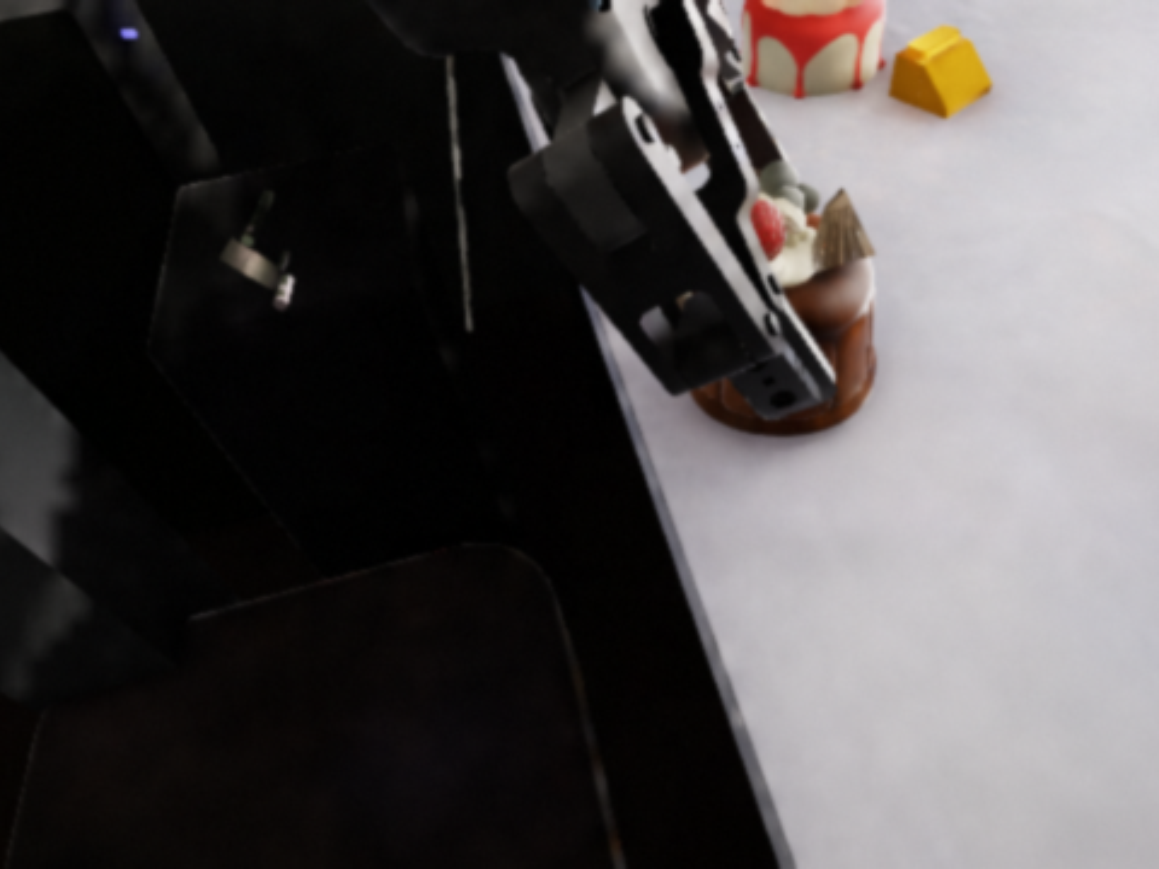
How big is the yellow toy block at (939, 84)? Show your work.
Physical span ~ 3.6 cm
Edge pixels: (915, 41), (956, 113)
Apparent span = sqrt((956 - 915)**2 + (113 - 41)**2) = 83 px
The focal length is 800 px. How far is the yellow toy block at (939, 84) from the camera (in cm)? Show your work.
Depth = focal length * physical span / apparent span = 800 * 3.6 / 83 = 34.7 cm
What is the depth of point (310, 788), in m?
0.70
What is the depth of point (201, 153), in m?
0.91
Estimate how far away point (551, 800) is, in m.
0.67
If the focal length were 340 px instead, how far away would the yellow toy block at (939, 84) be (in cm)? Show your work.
Depth = focal length * physical span / apparent span = 340 * 3.6 / 83 = 14.7 cm
